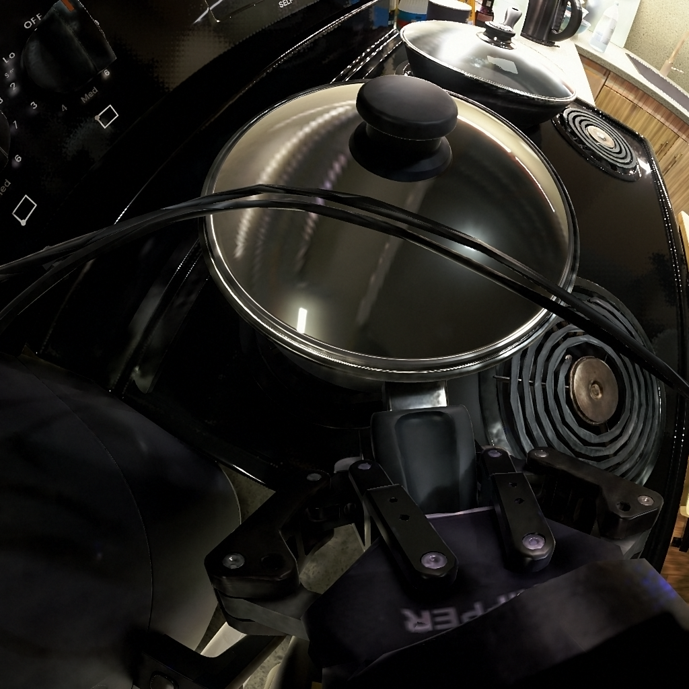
Q: Straight-line distance, point [379, 540] to point [46, 423]?
a: 15.0 cm b: 21.3 cm
A: a
Q: Tell me the distance from the viewpoint to point [186, 37].
a: 25.9 cm b: 14.9 cm
A: b
Q: the depth at the cookware at [454, 42]?
a: 20.7 cm b: 29.9 cm
A: b
